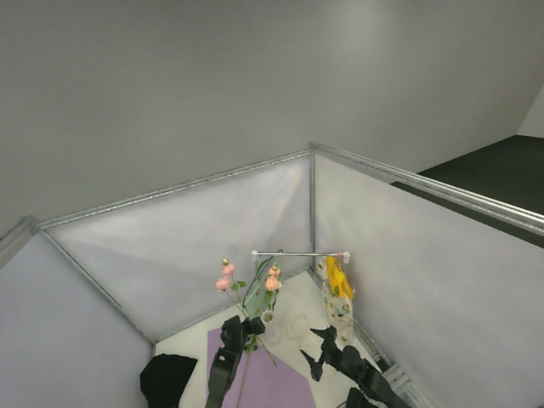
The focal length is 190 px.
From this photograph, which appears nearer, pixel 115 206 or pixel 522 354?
pixel 522 354

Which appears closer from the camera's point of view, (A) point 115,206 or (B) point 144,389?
(A) point 115,206

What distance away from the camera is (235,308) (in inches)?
52.64

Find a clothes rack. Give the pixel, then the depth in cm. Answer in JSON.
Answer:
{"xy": [253, 253], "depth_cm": 100.4}

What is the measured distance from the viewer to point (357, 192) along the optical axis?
86.3 centimetres

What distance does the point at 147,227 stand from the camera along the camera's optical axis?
902mm

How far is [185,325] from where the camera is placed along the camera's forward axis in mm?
1297

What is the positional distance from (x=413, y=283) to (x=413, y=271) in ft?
0.186

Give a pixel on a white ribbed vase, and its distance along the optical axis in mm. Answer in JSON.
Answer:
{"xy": [274, 330], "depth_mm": 1062}

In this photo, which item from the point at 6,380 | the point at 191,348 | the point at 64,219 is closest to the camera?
the point at 6,380

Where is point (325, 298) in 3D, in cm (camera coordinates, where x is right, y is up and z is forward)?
(33.5, -58.9, 119.5)

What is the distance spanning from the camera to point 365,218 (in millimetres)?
871

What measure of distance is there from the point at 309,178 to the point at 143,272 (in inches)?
40.96

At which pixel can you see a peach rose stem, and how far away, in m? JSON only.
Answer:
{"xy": [269, 293], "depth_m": 1.036}

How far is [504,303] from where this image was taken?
0.507 m

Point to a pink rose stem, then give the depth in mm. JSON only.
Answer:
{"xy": [224, 286], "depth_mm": 811}

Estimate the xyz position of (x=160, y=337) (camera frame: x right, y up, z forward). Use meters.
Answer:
(-0.728, -0.866, 1.252)

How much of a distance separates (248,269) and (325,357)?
2.435ft

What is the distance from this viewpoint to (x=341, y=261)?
3.856 feet

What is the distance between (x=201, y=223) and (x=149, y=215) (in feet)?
0.780

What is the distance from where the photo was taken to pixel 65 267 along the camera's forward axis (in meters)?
0.777
